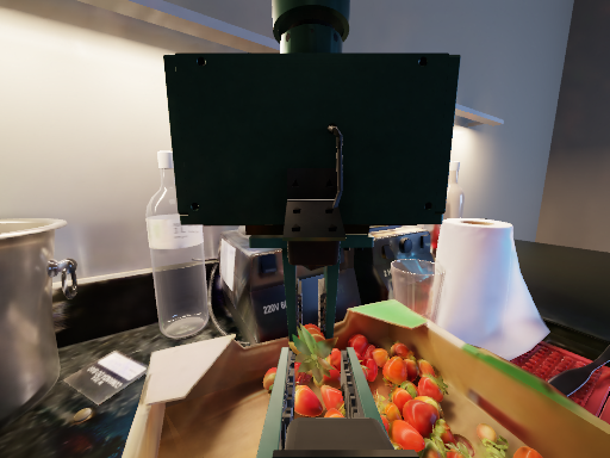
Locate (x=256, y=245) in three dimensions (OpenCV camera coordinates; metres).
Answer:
(-0.028, 0.009, 0.138)

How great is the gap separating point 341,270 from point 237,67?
0.34 metres

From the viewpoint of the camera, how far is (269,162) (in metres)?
0.13

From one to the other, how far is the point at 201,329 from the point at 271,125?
42.2cm

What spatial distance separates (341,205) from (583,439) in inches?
10.58

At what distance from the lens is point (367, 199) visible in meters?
0.13

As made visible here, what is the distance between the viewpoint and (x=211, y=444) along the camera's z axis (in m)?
0.23

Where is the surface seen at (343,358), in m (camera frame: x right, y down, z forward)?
(0.021, 0.071, 0.131)

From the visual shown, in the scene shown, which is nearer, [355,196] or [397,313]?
[355,196]

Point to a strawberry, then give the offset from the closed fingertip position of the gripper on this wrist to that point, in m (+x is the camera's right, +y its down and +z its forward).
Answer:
(403, 396), offset (0.097, 0.097, 0.112)

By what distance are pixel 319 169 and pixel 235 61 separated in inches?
2.69

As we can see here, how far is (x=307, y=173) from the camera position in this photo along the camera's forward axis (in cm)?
12.7

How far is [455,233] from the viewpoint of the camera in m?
0.35

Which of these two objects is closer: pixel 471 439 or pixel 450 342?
pixel 471 439

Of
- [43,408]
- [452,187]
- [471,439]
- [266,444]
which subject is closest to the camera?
[266,444]

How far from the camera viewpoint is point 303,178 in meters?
0.13

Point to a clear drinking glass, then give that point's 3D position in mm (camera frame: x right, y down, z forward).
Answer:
(422,296), at (173, 99, 349)

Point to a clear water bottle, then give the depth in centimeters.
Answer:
[174, 267], 38.0 centimeters

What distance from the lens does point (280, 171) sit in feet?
0.42

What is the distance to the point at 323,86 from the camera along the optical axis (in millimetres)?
121
